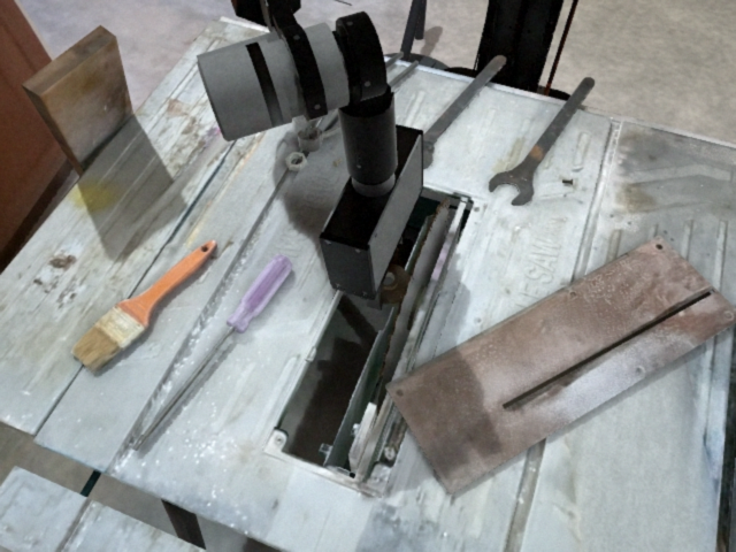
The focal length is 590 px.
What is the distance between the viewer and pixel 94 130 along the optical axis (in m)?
0.726

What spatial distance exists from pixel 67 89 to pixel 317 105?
34.6 cm

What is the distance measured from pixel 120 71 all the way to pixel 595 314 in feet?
1.904

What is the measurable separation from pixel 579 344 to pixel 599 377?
3.8 centimetres

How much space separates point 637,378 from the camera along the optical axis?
1.894ft

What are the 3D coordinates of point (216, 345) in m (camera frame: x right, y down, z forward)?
(-0.152, 0.070, 0.594)

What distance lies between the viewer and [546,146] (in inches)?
29.19

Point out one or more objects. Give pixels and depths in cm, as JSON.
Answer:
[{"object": "open end wrench", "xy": [428, 158], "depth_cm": 73.3}, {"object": "orange handled paint brush", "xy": [99, 339], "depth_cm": 60.1}, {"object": "purple handled screwdriver", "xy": [258, 290], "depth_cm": 61.5}, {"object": "wooden plank", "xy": [93, 69], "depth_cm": 60.5}, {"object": "brown throat plate", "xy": [642, 301], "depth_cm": 62.0}]

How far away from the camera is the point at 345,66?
39.0 centimetres

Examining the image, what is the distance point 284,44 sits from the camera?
381 millimetres

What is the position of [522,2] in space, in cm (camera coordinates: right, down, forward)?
(29.8, -52.7, 113.9)

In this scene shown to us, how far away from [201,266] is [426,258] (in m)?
0.247

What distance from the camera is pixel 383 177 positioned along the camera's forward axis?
19.03 inches

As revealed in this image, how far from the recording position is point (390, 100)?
1.420 feet

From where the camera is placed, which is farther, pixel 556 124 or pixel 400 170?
pixel 556 124

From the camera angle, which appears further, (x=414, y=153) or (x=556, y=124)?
(x=556, y=124)

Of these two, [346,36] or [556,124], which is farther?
[556,124]

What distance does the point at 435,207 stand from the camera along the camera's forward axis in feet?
3.342
